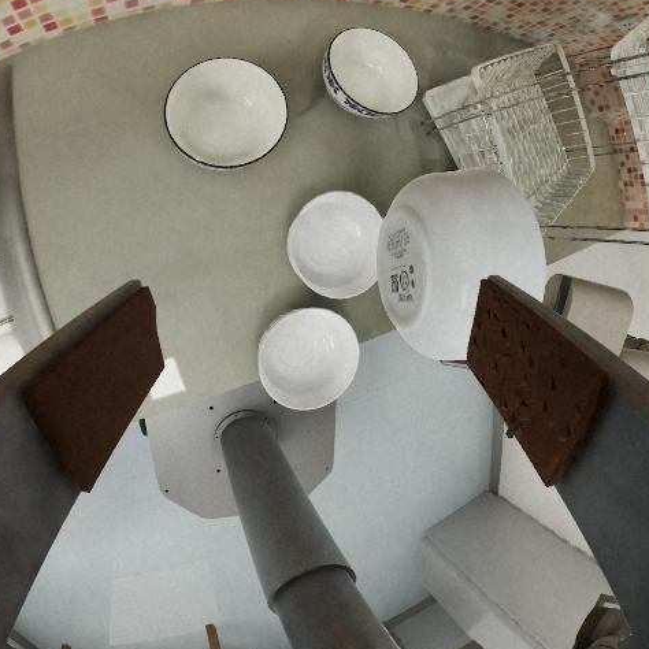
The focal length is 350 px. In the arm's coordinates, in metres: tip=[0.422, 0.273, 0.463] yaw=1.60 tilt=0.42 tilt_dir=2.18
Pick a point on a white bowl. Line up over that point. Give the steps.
White bowl: pixel (225, 126)
Where the gripper would land: (210, 266)
Offset right in the picture ≈ 0.022 m
Offset up in the picture ≈ 0.195 m
Picture right, in the arm's axes = (cos(yaw), sin(yaw)) = (cos(1.60), sin(1.60)) = (-0.029, 1.000)
Picture up, in the arm's axes = (-sin(yaw), cos(yaw)) = (-1.000, -0.029)
Move = offset right × picture right + offset up × picture up = 0.022 × (-0.029, 1.000) + 0.195 × (-1.000, -0.029) = (-0.196, 0.016) m
Target = tip + move = (0.422, 0.273) + (-0.196, 0.016) = (0.226, 0.289) m
Distance to move = √((-0.196)² + 0.016²) = 0.197 m
Lined up to begin with (within 0.02 m)? 0.197 ≥ 0.02, so no
